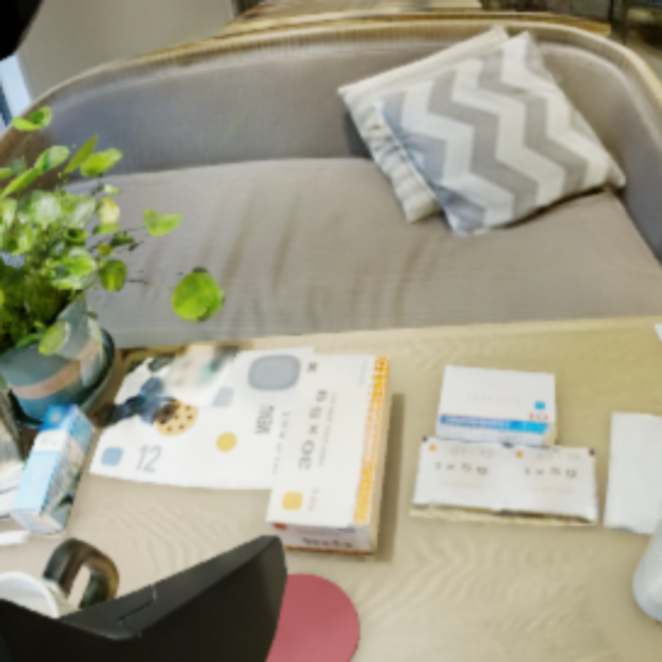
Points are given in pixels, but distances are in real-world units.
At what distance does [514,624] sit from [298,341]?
354 mm

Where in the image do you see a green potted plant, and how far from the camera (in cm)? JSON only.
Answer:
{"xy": [30, 320], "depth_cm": 47.3}

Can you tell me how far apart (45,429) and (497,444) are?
0.43 m

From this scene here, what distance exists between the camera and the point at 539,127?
986 mm

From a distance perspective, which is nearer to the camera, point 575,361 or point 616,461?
point 616,461

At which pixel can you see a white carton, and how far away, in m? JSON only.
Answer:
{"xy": [339, 405], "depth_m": 0.427}

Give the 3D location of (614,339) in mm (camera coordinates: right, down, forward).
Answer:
(293, 7, 496)

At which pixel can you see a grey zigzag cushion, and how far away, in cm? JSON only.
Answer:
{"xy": [514, 147], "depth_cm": 99.0}

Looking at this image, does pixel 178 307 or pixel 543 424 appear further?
pixel 178 307

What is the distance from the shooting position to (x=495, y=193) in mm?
1010

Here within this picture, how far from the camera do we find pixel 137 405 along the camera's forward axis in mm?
533

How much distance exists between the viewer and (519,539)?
367 mm

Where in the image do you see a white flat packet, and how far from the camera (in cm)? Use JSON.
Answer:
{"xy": [497, 483], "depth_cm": 40.0}

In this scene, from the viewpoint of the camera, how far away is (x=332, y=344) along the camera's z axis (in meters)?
0.56

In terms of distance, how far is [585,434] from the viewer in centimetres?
42.2

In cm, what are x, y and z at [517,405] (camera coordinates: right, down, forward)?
(15.8, 6.4, 43.0)

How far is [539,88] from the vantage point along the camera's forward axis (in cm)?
100.5

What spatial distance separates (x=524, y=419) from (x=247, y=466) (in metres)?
0.24

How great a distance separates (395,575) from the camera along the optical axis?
0.37m

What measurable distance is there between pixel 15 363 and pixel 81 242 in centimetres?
13.7

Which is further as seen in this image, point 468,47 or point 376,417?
point 468,47

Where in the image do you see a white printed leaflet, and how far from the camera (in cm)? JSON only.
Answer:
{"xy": [186, 458], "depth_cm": 47.4}
